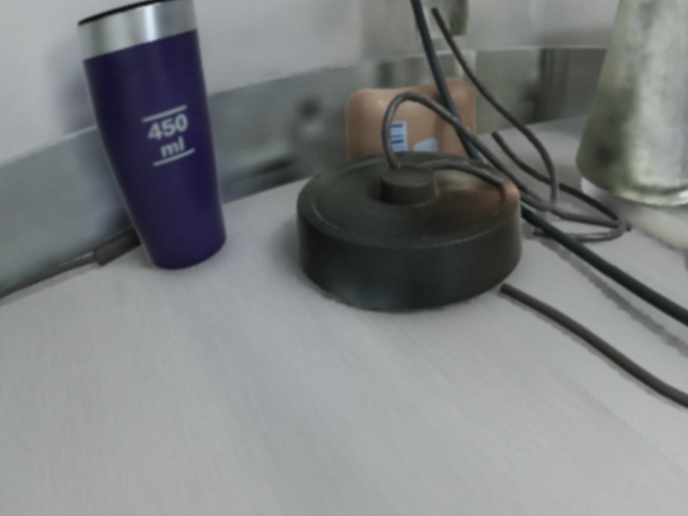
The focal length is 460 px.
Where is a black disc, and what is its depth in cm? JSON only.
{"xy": [366, 242], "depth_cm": 23.9}
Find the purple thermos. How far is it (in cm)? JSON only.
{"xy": [153, 146], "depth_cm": 23.5}
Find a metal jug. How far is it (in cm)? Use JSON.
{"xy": [666, 114], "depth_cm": 28.0}
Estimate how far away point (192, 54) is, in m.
0.233
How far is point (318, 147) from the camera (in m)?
0.402
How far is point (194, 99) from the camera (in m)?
0.244
